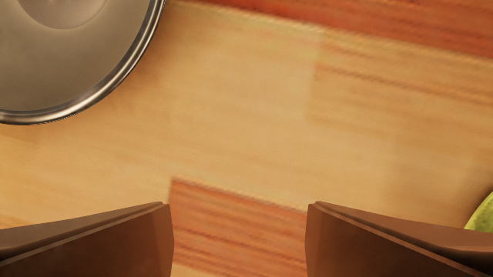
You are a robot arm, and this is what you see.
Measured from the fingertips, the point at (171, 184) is 8.7 centimetres away.
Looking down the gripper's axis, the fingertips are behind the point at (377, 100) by 6.8 centimetres.
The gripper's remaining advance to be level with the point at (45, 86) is 7.9 centimetres.
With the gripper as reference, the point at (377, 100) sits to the right.
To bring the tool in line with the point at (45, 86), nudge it left.
